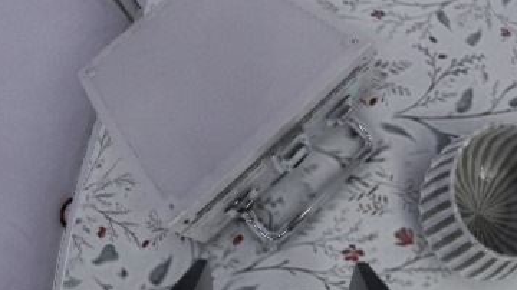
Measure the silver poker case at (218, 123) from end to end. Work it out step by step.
Actual span ≈ 19.6 cm
Opposite edges: (140, 188), (342, 20)
Apparent span = sqrt((342 - 140)^2 + (188 - 20)^2) = 263 px
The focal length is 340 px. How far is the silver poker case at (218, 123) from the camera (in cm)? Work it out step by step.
Depth = focal length * actual span / apparent span = 340 * 19.6 / 263 = 25.3 cm
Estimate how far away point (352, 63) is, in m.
0.24
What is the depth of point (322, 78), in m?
0.23
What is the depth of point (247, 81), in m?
0.25
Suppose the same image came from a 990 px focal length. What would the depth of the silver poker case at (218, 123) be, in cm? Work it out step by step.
Depth = focal length * actual span / apparent span = 990 * 19.6 / 263 = 73.8 cm
